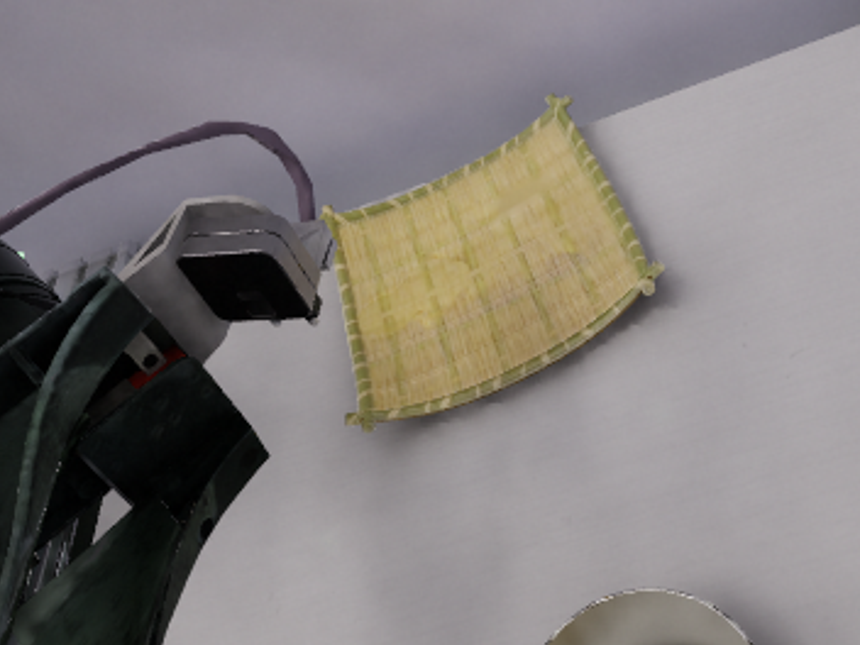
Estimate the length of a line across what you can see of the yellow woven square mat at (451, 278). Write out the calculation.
Real size ≈ 21.1 cm
Endpoints: (347, 330), (617, 196)
Size in the image = √((617 − 347)² + (330 − 196)²) = 301 px
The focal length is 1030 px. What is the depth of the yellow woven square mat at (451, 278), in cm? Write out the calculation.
Depth = focal length × real size ÷ size in the image = 1030 × 21.1 ÷ 301 = 72.2 cm
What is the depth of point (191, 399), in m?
0.392
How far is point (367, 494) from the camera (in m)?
0.637
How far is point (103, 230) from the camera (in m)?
0.903
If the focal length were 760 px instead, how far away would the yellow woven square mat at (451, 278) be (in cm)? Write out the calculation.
Depth = focal length × real size ÷ size in the image = 760 × 21.1 ÷ 301 = 53.3 cm
